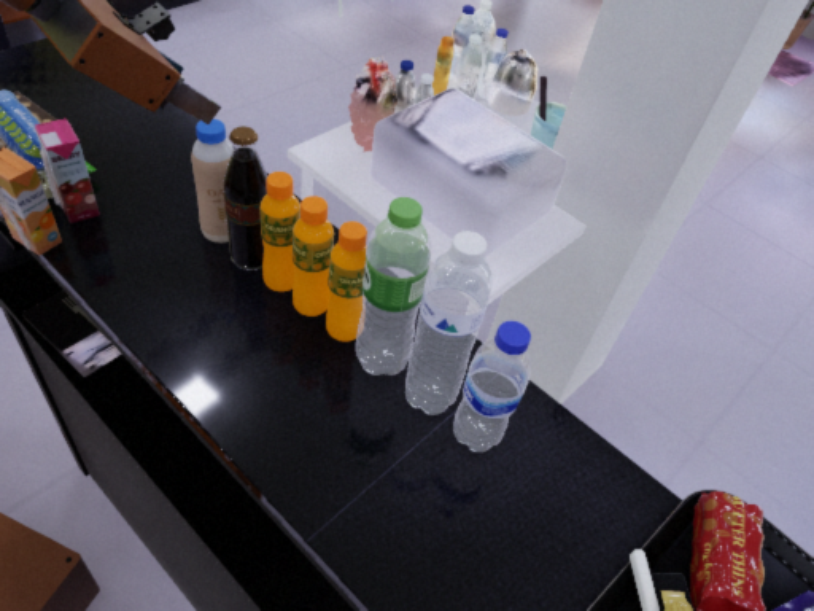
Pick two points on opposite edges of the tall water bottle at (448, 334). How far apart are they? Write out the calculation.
Real span ≈ 5.8 cm
Edge pixels: (416, 326), (475, 342)
Span in the image = √((475 − 416)² + (342 − 326)²) = 61 px
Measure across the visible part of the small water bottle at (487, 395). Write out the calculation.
Real span ≈ 5.3 cm
Edge pixels: (464, 387), (516, 407)
Span in the image = √((516 − 464)² + (407 − 387)²) = 56 px
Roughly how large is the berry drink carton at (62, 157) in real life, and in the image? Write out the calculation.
Real span ≈ 12.7 cm
Edge pixels: (52, 121), (80, 220)
Span in the image = √((80 − 52)² + (220 − 121)²) = 103 px
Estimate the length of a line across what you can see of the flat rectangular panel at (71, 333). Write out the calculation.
Real span ≈ 7.3 cm
Edge pixels: (55, 348), (86, 320)
Span in the image = √((86 − 55)² + (348 − 320)²) = 42 px
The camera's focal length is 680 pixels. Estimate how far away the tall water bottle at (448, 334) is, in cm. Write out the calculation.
Depth = focal length × real span / span in the image = 680 × 5.8 / 61 = 64.7 cm
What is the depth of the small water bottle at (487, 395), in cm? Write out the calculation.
Depth = focal length × real span / span in the image = 680 × 5.3 / 56 = 64.4 cm
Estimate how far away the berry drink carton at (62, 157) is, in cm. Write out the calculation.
Depth = focal length × real span / span in the image = 680 × 12.7 / 103 = 83.8 cm
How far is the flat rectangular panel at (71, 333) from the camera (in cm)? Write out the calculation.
Depth = focal length × real span / span in the image = 680 × 7.3 / 42 = 118.2 cm
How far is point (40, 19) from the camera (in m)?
0.58
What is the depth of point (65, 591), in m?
1.49
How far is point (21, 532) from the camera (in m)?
1.52
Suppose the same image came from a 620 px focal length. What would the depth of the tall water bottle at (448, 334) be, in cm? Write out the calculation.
Depth = focal length × real span / span in the image = 620 × 5.8 / 61 = 59.0 cm
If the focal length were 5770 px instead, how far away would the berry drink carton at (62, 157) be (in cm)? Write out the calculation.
Depth = focal length × real span / span in the image = 5770 × 12.7 / 103 = 711.4 cm
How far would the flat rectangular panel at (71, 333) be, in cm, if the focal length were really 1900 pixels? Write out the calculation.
Depth = focal length × real span / span in the image = 1900 × 7.3 / 42 = 330.2 cm
